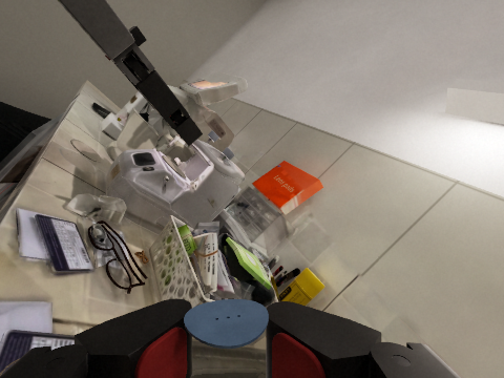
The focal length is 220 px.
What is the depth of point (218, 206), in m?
0.553
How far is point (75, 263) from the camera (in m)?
0.270
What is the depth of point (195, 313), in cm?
12.3
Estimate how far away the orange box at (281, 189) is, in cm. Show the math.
Real size ≈ 15.5 cm
Opposite edges: (268, 199), (306, 172)
Apparent size = sqrt((306 - 268)^2 + (199 - 172)^2) = 47 px
Distance = focal length * real size / apparent size = 220 * 15.5 / 47 = 72.6 cm
